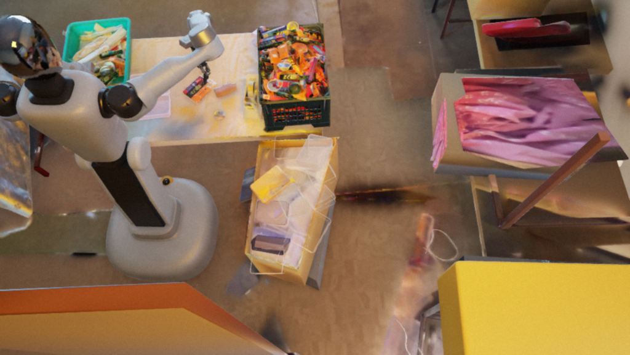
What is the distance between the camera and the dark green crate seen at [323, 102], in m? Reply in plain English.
Along the camera's viewing axis, the dark green crate seen at [323, 102] is 1.89 meters out.
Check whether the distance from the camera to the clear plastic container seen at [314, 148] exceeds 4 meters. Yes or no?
No.
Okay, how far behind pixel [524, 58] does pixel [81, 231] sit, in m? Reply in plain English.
Behind pixel [524, 58], at a greater camera distance, sits pixel [81, 231], by 0.54 meters.
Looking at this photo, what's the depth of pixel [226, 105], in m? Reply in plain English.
The distance between the lens and pixel [226, 105] is 2.12 meters.
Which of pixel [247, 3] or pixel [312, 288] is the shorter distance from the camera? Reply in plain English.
Of pixel [247, 3] and pixel [312, 288], the one in front from the camera's view is pixel [312, 288].
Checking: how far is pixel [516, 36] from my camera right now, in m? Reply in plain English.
The distance between the lens and pixel [516, 36] is 2.08 meters.
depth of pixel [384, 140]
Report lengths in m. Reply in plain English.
By my estimate, pixel [384, 140] is 2.77 meters from the camera.
